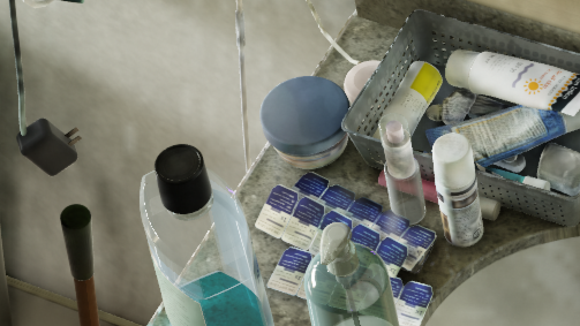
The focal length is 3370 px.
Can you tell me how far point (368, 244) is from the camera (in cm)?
294.8

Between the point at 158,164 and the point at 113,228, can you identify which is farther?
the point at 113,228

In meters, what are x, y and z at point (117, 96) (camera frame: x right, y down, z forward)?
(-0.179, -0.069, 3.490)

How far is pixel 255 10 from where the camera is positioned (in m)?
3.24

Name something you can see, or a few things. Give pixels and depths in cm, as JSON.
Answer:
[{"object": "soap dispenser", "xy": [363, 325], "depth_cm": 280.3}]

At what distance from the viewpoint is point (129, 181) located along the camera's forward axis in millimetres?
3612

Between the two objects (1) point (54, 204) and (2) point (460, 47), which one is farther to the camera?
(1) point (54, 204)

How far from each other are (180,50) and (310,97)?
1.198 feet

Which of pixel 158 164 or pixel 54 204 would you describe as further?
pixel 54 204

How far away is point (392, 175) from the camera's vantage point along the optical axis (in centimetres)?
293.1

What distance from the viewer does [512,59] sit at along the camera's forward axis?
3020 mm

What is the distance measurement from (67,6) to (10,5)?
10.7 centimetres

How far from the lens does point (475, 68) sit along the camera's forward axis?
3019 mm

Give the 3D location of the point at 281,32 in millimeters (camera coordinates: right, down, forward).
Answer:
(-8, -126, 3246)

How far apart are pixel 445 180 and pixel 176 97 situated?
1.998 feet

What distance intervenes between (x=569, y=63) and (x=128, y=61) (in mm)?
589

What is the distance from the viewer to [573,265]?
3.00 metres

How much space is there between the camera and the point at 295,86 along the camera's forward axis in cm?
303.2
